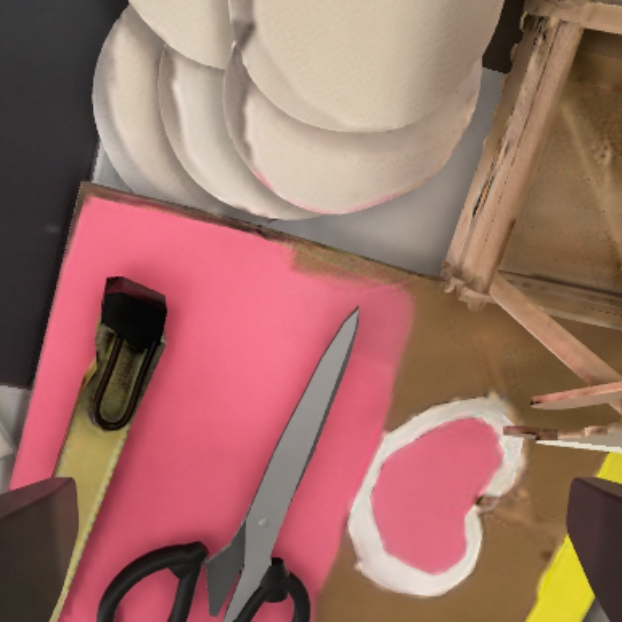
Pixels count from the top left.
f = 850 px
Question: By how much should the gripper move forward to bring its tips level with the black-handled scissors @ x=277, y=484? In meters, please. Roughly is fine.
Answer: Roughly 0.14 meters

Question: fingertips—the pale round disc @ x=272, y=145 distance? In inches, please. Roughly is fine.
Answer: Roughly 5 inches

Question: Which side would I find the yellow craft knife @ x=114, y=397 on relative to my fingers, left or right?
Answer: Left

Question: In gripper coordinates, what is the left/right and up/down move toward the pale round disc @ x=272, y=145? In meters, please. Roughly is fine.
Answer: Left: 0.01 meters and up: 0.04 meters

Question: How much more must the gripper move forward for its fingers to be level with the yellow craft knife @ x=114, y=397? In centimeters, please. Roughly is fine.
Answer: Roughly 12 centimeters

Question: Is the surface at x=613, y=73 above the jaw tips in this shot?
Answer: Yes

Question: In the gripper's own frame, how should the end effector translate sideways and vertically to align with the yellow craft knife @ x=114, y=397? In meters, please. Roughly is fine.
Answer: Left: 0.06 meters and down: 0.04 meters

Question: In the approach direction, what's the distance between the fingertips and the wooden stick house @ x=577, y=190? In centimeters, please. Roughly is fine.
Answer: Roughly 16 centimeters

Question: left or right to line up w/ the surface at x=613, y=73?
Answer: Right

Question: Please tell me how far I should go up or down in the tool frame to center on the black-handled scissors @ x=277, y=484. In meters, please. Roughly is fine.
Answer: Down: 0.08 meters

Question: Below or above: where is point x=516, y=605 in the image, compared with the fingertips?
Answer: Below

